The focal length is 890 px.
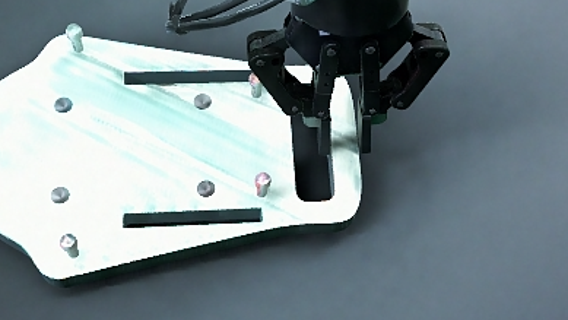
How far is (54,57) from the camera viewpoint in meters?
0.669

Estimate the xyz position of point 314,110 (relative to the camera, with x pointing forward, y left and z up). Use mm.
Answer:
(613, -21, 34)

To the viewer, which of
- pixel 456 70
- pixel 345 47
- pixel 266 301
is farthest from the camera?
pixel 456 70

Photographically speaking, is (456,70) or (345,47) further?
(456,70)

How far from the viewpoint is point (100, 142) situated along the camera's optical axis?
64.2cm

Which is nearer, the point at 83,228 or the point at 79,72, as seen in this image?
the point at 83,228

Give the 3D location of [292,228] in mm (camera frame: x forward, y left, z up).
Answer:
(631, -6, -49)

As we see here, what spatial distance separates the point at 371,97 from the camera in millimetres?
607

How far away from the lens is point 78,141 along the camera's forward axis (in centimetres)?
64.2

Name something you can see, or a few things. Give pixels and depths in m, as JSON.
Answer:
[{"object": "pale flat plate", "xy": [27, 136], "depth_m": 0.641}]

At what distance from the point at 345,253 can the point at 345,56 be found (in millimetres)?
147

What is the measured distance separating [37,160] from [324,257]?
0.698 feet

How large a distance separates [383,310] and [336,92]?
16.6 centimetres

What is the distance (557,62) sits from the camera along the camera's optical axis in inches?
28.40

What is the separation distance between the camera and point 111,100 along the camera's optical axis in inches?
25.86

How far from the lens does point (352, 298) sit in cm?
62.8

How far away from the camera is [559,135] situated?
693 millimetres

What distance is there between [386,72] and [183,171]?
18.5 centimetres
